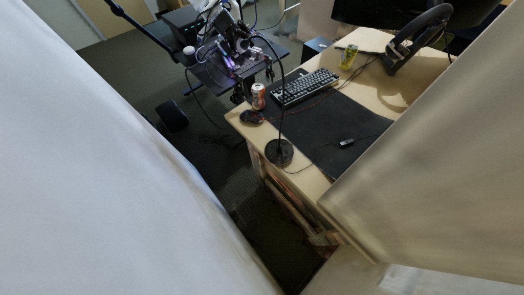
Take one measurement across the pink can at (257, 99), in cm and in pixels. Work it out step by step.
Actual span ≈ 12.6 cm
Edge pixels: (257, 82), (258, 110)
Span in pixels = √((258 − 257)² + (110 − 82)²) = 28 px
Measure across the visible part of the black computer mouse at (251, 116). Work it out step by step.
Actual span ≈ 12.1 cm
Edge pixels: (239, 114), (264, 118)
Span in pixels = √((264 − 239)² + (118 − 114)²) = 25 px
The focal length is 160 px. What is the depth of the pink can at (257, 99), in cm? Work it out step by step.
Distance from the camera = focal length × actual span / span in pixels = 160 × 12.6 / 28 = 72.0 cm
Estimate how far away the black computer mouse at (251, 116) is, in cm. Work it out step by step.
Distance from the camera = focal length × actual span / span in pixels = 160 × 12.1 / 25 = 77.4 cm
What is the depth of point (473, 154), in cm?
16.6
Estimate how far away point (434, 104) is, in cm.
16.6
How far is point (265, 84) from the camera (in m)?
2.080
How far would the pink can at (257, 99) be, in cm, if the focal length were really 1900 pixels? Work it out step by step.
Distance from the camera = focal length × actual span / span in pixels = 1900 × 12.6 / 28 = 855.0 cm
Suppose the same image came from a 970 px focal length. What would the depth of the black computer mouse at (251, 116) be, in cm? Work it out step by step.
Distance from the camera = focal length × actual span / span in pixels = 970 × 12.1 / 25 = 469.5 cm
